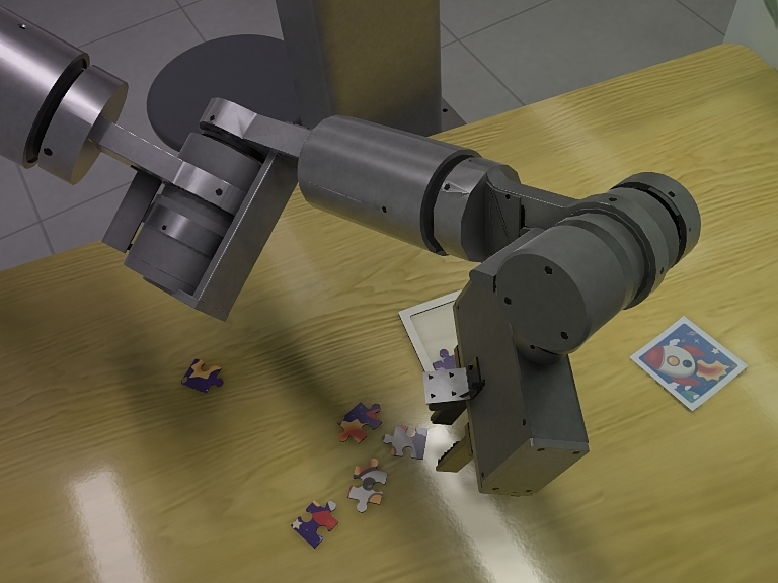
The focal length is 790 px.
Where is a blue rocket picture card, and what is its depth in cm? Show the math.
Position in the image: (693, 380)
Edges: (658, 335), (720, 388)
Apparent span = sqrt((720 - 658)**2 + (388 - 335)**2) = 82 px
Actual span ~ 7.5 cm
Distance from the camera = focal length * actual span / apparent span = 790 * 7.5 / 82 = 72.3 cm
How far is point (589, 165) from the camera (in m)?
0.911
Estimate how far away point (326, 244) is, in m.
0.872
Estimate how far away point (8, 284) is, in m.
0.871
